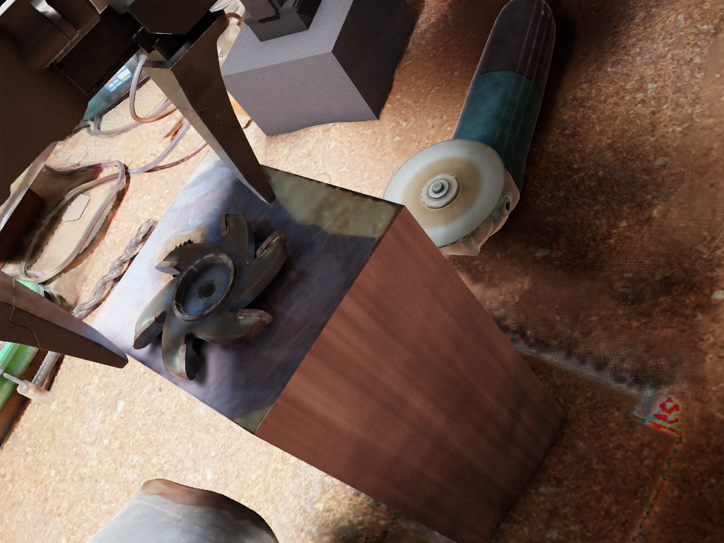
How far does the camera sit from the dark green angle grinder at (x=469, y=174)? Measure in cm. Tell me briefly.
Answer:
Maybe 48.5 cm.
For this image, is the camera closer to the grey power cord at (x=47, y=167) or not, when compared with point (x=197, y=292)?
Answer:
No.
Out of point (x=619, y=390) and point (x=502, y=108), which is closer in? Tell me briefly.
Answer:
Should be point (x=619, y=390).
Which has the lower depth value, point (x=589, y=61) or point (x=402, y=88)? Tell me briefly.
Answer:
The closer one is point (x=589, y=61).
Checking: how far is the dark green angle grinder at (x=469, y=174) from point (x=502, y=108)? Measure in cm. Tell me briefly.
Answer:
I get 8.0 cm.
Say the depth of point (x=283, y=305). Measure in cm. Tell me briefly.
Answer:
The depth is 27.9 cm.
